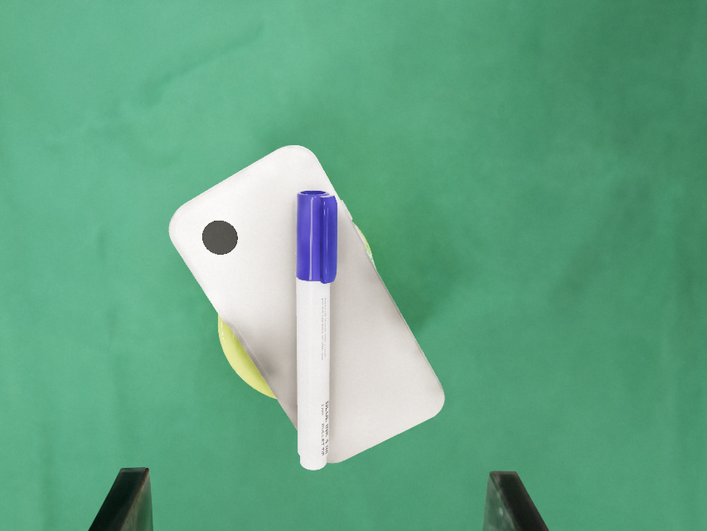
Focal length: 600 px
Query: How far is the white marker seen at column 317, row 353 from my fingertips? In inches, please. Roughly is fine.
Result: 4
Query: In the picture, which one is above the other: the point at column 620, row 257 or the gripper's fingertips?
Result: the point at column 620, row 257
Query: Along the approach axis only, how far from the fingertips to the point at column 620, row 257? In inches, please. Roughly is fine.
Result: 9
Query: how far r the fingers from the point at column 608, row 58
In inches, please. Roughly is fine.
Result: 12
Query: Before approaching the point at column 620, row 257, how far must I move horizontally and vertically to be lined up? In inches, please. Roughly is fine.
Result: right by 8, up by 0
